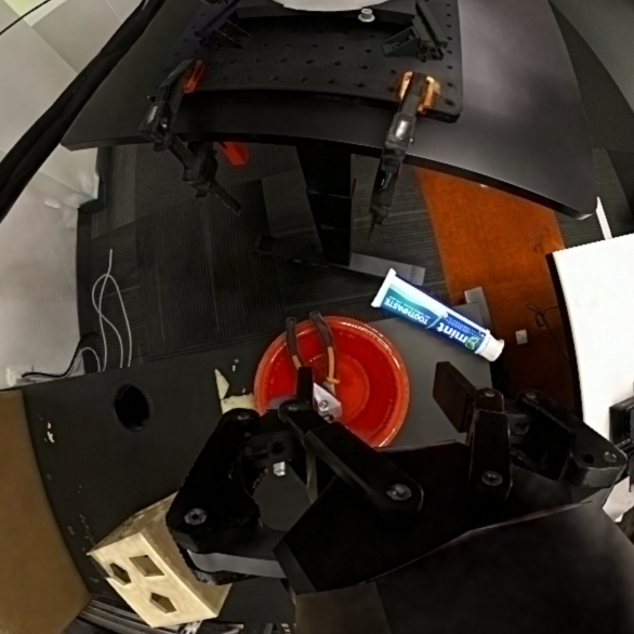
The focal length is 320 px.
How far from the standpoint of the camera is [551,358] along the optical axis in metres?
1.056

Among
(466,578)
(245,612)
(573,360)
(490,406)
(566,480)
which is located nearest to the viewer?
(466,578)

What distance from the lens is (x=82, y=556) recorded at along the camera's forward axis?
415 millimetres

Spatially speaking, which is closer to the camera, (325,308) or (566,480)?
(566,480)

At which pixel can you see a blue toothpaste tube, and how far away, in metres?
(424, 304), 0.372 metres

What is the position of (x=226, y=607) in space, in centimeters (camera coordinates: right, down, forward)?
(-16.4, 50.9, 38.9)

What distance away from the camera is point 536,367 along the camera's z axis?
3.482ft

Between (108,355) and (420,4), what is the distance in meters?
1.524

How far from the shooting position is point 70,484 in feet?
1.394

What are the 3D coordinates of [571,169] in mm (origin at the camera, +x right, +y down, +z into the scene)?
(237, -141, 213)

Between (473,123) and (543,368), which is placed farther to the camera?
(543,368)

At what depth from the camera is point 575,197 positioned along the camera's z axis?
0.212 metres

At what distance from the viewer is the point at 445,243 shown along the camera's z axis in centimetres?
113.2

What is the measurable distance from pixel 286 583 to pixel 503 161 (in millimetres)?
304

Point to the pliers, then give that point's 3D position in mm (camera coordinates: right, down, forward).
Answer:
(333, 407), at (20, 109, 378)

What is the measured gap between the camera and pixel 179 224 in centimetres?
123.4

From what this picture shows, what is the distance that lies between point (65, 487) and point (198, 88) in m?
0.682

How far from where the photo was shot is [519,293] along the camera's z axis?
3.576ft

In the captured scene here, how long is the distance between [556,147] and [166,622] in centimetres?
71.5
